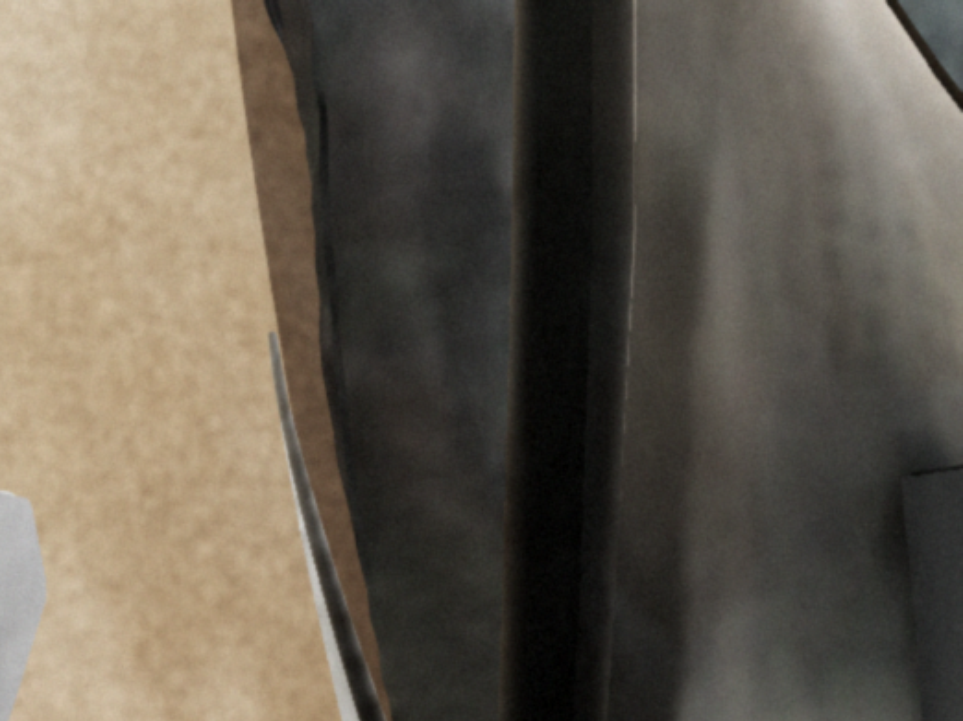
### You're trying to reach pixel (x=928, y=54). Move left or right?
I'm going with right.

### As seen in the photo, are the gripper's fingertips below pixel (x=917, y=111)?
Yes.

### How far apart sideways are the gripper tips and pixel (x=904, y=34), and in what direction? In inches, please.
Maybe 1.9 in right.

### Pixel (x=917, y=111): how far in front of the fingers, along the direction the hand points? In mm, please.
10 mm.

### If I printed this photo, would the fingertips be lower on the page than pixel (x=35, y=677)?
No.

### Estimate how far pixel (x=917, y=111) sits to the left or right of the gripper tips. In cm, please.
4.2 cm right or so.

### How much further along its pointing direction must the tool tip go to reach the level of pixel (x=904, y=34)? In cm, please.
2.7 cm or so.

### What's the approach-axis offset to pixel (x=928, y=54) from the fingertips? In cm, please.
2.5 cm more.

